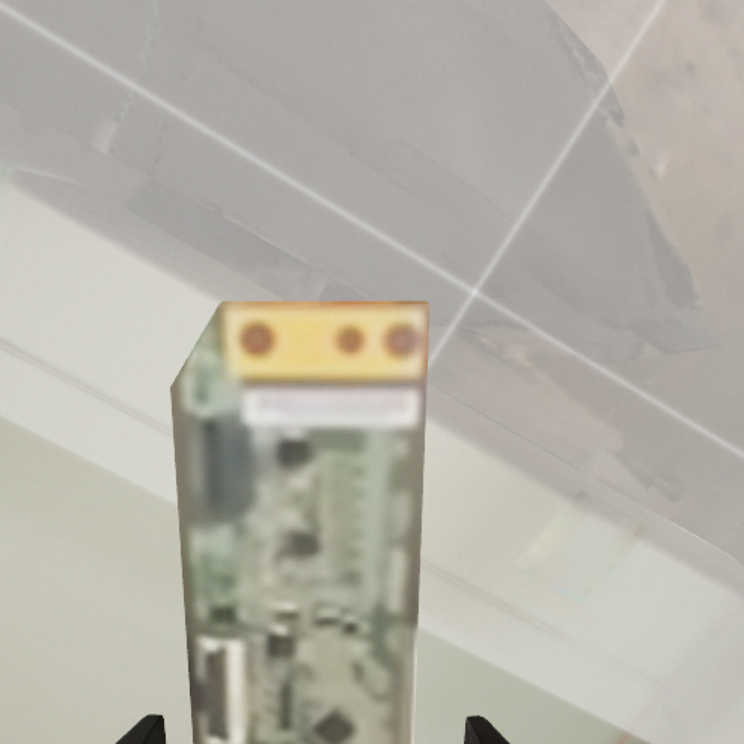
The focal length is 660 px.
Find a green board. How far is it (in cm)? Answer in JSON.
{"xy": [274, 689], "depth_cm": 11.5}
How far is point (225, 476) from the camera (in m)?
0.103
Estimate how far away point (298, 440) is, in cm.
10.2
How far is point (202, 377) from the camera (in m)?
0.099
